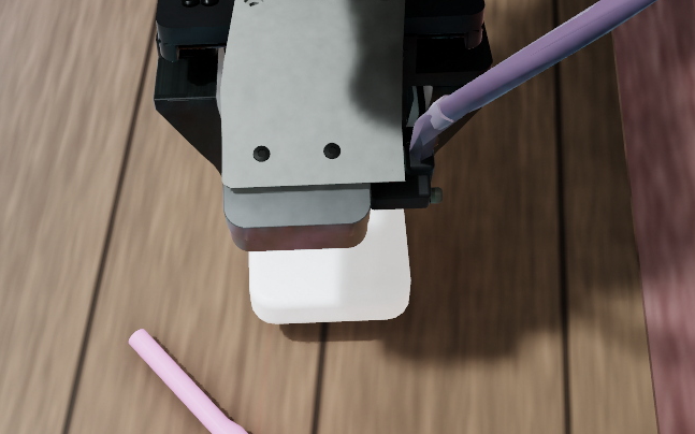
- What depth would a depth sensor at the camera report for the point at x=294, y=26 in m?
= 0.331
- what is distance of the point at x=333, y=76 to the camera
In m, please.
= 0.322
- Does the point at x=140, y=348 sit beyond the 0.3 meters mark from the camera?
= Yes.
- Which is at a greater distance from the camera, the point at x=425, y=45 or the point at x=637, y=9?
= point at x=425, y=45
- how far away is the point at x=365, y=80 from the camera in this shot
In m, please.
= 0.322
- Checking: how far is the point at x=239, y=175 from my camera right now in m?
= 0.311
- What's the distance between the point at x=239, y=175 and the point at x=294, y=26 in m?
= 0.052
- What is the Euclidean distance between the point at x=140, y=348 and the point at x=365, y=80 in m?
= 0.151
